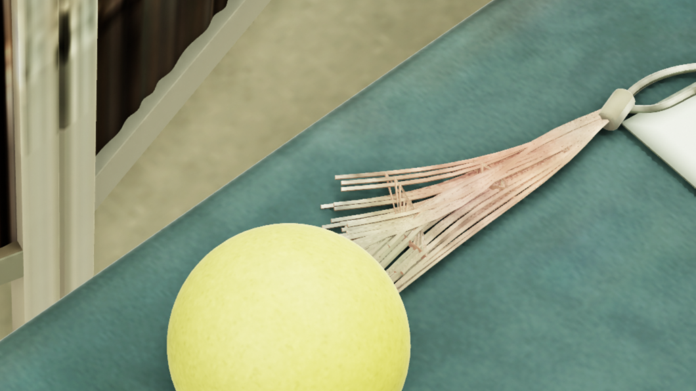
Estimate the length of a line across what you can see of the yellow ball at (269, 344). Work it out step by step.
Real span ≈ 5.2 cm
Edge pixels: (166, 344), (410, 344)
Span in the image = 410 - 166 = 244 px
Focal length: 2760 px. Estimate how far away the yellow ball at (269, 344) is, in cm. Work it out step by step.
Depth = focal length · real span / span in the image = 2760 · 5.2 / 244 = 58.8 cm
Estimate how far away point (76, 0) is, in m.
1.324
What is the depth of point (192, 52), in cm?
151.2
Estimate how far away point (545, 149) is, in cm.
66.7
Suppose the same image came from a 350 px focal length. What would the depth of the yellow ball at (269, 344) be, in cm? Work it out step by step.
Depth = focal length · real span / span in the image = 350 · 5.2 / 244 = 7.5 cm
